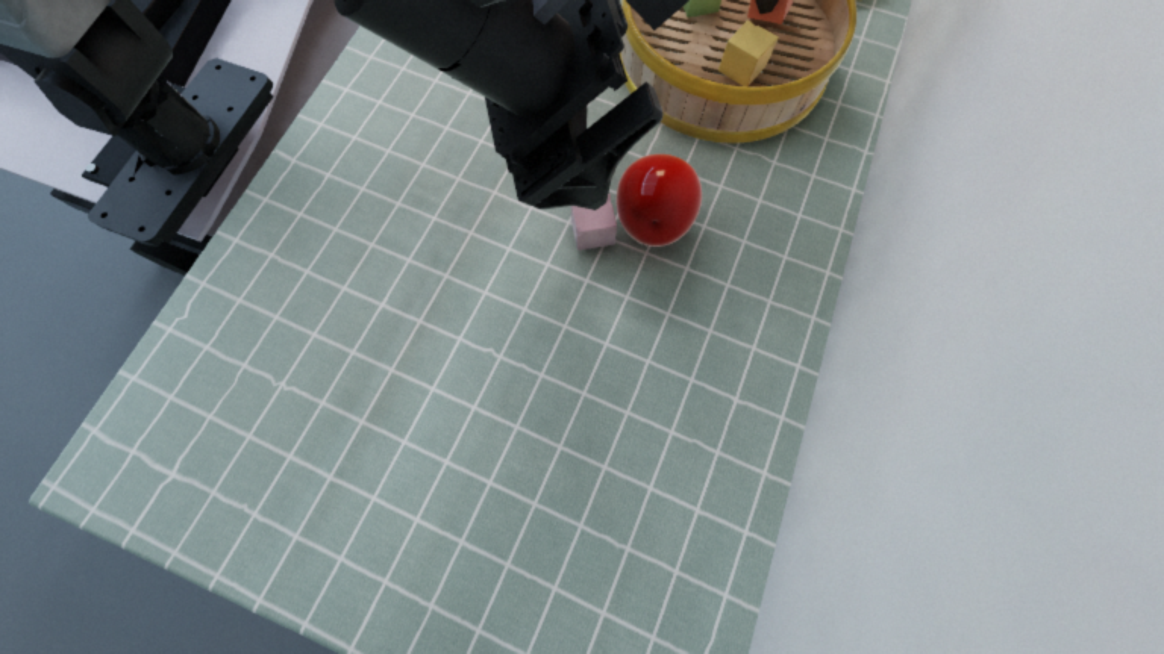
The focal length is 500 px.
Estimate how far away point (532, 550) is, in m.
0.380
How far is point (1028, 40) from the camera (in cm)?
29.3
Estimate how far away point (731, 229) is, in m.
0.465
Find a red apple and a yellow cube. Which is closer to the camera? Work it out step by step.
Red apple: pixel (650, 211), depth ≈ 39.7 cm
Yellow cube: pixel (754, 40), depth ≈ 45.7 cm
Depths: 39.7 < 45.7
Closer to the camera: red apple
